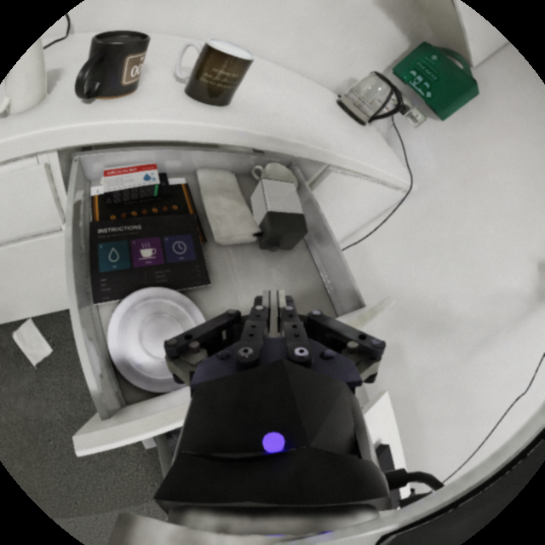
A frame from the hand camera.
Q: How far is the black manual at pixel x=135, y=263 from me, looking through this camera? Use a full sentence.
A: The depth of the black manual at pixel x=135, y=263 is 0.331 meters.
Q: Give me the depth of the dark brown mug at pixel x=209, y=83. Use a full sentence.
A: By my estimate, the dark brown mug at pixel x=209, y=83 is 0.253 meters from the camera.
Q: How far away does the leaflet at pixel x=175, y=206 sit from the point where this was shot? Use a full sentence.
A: The leaflet at pixel x=175, y=206 appears at a camera distance of 0.415 meters.
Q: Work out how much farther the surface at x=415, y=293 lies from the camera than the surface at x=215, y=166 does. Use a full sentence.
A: From the camera, the surface at x=415, y=293 is more distant than the surface at x=215, y=166 by 0.461 meters.
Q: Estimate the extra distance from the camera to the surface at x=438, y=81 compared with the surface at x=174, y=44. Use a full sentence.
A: Along the depth axis, the surface at x=438, y=81 lies beyond the surface at x=174, y=44 by 0.170 meters.
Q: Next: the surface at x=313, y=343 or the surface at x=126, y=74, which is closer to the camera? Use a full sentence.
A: The surface at x=313, y=343 and the surface at x=126, y=74 differ in depth, and the closer of them is the surface at x=313, y=343.
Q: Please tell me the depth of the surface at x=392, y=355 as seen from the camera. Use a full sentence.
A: Measured from the camera, the surface at x=392, y=355 is 1.083 meters away.
